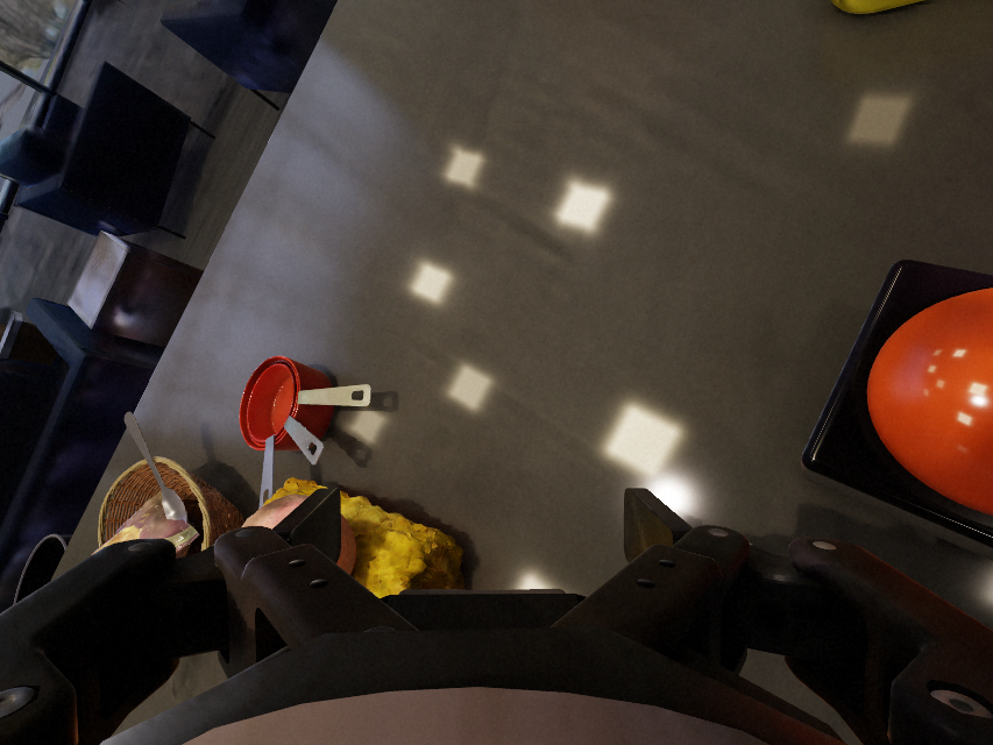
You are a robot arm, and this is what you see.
Operator: Is it an upward or downward move in the gripper's image to point at the spot at <943, 135>? Use a full sentence.
Robot: As shown by the wrist cam, the gripper reaches the spot at <943, 135> in aim by moving up.
Operator: what's the side-to-side gap from the fingers to the measuring cup @ <270, 399>
Round it. Use a full sentence.
Robot: To be in line with the measuring cup @ <270, 399>, the fingertips should slide 22 centimetres to the left.
Operator: Measured only along the gripper's pointing direction, how far away from the fingertips is the red measuring cups @ <309, 408>? Round it. Use a full sentence.
Robot: The fingertips would draw level with the red measuring cups @ <309, 408> after a forward move of 30 centimetres.
Operator: How much does the wrist need to advance for the fingertips to be even with the measuring cup @ <270, 399>? Round it. Use a full sentence.
Robot: The forward offset of the measuring cup @ <270, 399> from the gripper's fingertips along the gripper's axis is 35 centimetres.
Operator: Relative to the gripper, is the red measuring cups @ <309, 408> on the left? Return a boolean.
Robot: True
